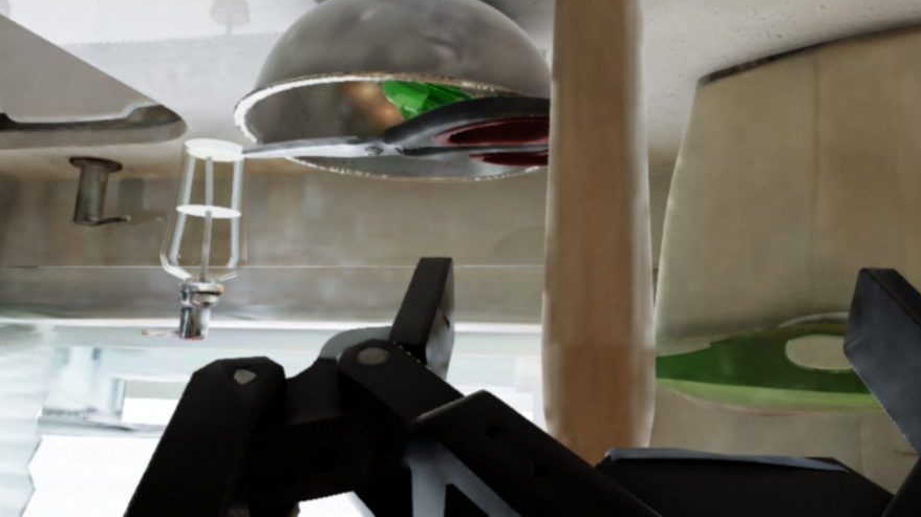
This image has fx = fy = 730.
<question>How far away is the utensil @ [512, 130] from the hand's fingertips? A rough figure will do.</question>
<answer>About 23 cm straight-line.</answer>
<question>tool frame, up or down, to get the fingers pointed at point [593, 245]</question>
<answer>For pointing at point [593, 245], the required vertical shift in gripper coordinates is down.</answer>
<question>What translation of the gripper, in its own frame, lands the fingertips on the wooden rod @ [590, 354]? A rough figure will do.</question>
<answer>Head 1 cm to the left, 5 cm down and 5 cm forward.</answer>
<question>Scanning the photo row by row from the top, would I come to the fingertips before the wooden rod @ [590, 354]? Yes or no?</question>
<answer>Yes.</answer>
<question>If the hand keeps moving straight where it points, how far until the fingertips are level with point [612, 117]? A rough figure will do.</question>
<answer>It's 9 cm.</answer>
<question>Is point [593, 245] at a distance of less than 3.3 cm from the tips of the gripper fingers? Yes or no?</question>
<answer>No</answer>
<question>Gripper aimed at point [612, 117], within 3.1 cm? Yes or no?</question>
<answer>Yes</answer>
